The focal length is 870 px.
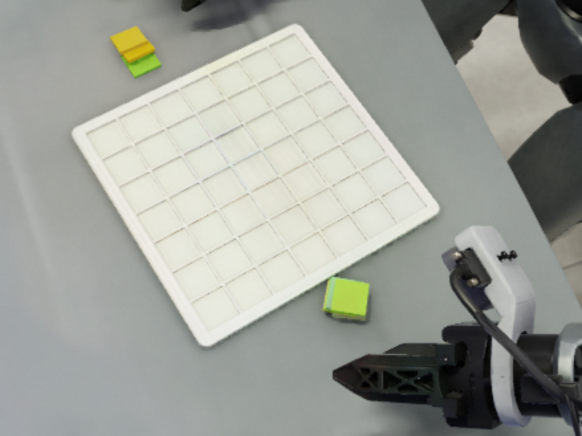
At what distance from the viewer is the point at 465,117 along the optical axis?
2.528ft

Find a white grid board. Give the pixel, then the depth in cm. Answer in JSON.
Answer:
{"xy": [268, 121], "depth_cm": 75.9}

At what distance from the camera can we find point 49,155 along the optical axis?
742 mm

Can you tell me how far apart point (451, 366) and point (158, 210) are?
0.988 feet

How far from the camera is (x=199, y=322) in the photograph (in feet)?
2.210

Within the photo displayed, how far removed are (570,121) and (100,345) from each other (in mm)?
491

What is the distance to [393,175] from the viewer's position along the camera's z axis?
738 mm

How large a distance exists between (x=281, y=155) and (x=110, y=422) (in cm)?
25.9

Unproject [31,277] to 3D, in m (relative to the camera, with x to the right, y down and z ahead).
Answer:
(-0.204, 0.047, 0.693)

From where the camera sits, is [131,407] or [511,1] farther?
[511,1]

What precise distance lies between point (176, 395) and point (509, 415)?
0.867 ft

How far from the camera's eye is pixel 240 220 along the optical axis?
28.18 inches

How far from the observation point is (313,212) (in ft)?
2.365

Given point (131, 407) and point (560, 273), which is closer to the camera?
point (131, 407)

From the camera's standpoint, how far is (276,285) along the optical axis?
27.22 inches

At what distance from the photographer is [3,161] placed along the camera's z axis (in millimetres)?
738

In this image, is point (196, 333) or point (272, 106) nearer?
point (196, 333)

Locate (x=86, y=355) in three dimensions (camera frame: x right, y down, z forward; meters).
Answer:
(-0.155, 0.105, 0.666)
